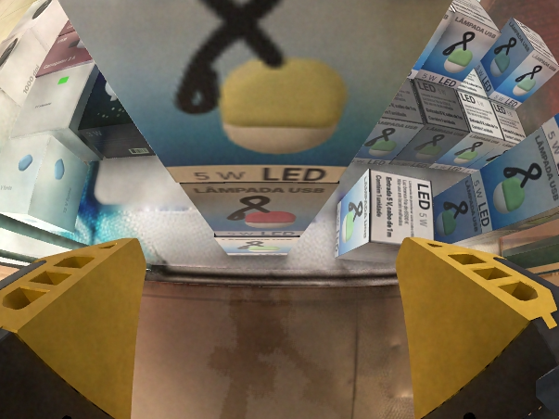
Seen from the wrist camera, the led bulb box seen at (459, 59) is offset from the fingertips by 192 mm to the right.
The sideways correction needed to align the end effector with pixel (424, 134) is 160 mm to the right.
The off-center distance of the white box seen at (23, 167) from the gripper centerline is 257 mm to the left.
